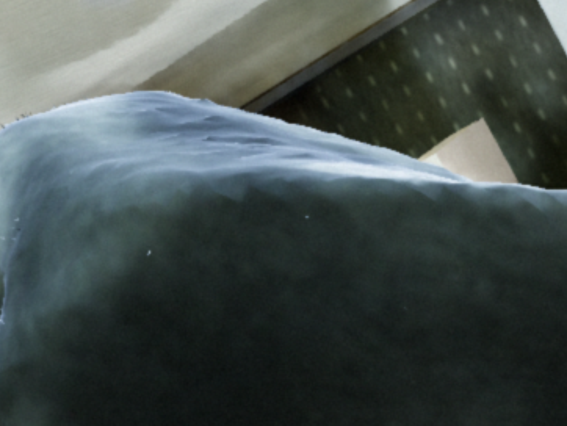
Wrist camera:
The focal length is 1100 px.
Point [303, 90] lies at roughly 107.9 centimeters from the camera.
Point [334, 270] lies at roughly 12.1 centimeters from the camera.
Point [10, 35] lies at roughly 37.7 centimeters from the camera.
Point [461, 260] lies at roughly 12.0 centimeters from the camera.
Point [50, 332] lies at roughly 12.3 centimeters from the camera.
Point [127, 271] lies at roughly 12.2 centimeters from the camera.
